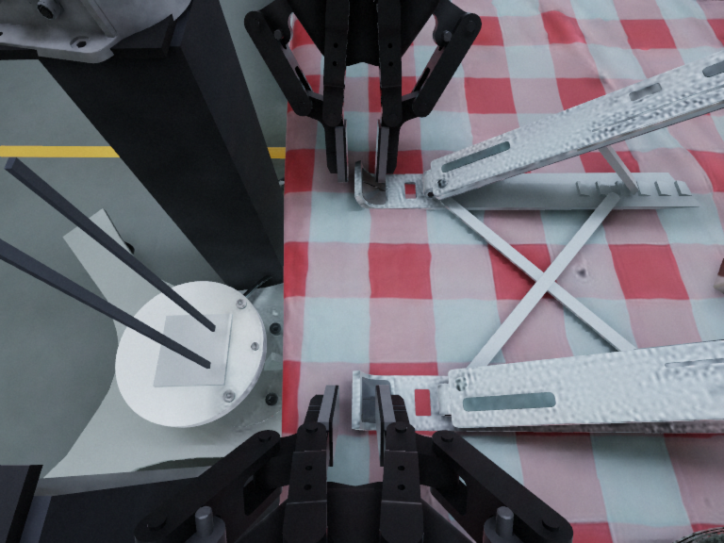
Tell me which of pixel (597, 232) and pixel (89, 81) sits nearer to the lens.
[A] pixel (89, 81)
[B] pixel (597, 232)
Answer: B
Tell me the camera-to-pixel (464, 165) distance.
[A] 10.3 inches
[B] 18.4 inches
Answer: A
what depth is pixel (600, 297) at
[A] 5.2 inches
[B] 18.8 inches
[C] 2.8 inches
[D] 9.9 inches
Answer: D
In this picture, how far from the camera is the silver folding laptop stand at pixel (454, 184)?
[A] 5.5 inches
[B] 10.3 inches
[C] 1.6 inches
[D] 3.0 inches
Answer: B
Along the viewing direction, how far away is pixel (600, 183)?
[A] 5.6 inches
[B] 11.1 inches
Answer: B
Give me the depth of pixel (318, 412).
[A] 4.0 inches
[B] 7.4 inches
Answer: B
